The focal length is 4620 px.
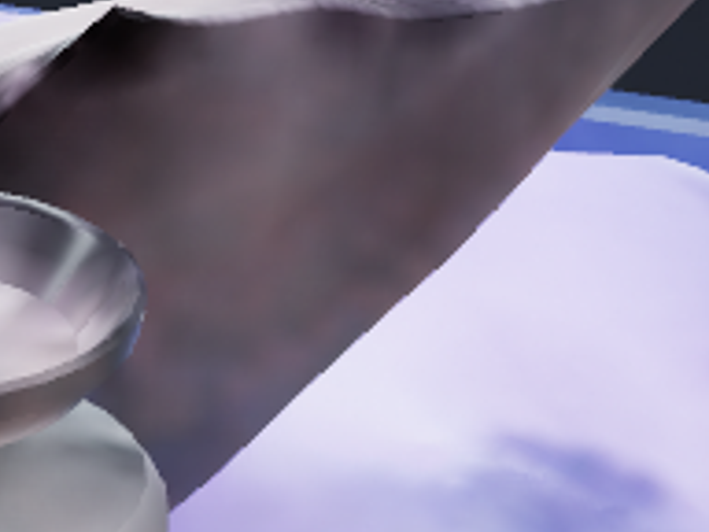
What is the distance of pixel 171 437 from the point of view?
396 millimetres

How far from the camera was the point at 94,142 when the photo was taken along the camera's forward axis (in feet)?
1.156

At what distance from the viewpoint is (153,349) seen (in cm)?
38.3

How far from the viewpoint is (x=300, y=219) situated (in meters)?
0.377

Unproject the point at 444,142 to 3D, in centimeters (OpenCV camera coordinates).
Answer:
(0.7, -1.0, 37.4)

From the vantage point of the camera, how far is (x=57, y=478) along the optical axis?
334mm

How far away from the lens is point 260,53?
359 mm

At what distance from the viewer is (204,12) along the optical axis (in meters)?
0.355

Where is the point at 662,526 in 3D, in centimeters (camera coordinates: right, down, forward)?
(3.4, 2.9, 51.3)

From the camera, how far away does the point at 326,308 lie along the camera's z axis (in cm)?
38.8

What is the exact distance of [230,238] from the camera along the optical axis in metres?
0.375
